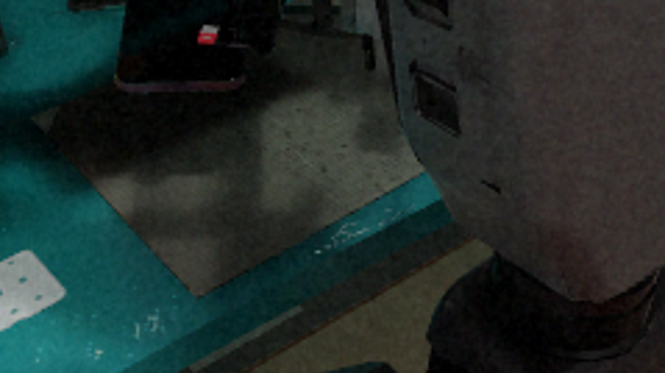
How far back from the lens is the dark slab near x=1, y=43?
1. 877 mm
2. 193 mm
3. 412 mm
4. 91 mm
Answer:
1
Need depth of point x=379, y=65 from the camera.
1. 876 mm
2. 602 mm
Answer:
1
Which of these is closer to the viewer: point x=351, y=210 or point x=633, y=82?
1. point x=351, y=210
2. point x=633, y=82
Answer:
2
